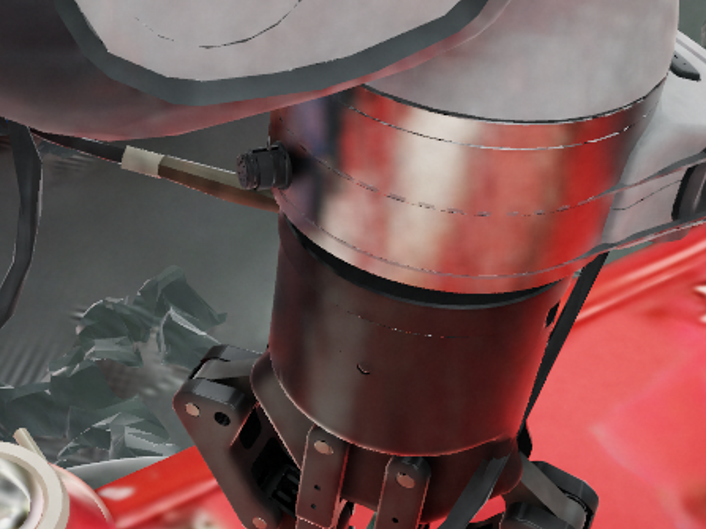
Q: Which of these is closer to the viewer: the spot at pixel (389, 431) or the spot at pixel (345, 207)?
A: The spot at pixel (345, 207)
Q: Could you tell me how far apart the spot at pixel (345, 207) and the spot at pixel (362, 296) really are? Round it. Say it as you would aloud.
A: One inch
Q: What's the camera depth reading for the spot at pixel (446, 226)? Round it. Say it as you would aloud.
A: Ten inches
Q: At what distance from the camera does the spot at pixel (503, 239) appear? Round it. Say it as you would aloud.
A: Ten inches
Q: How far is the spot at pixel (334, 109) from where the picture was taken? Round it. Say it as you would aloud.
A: Ten inches
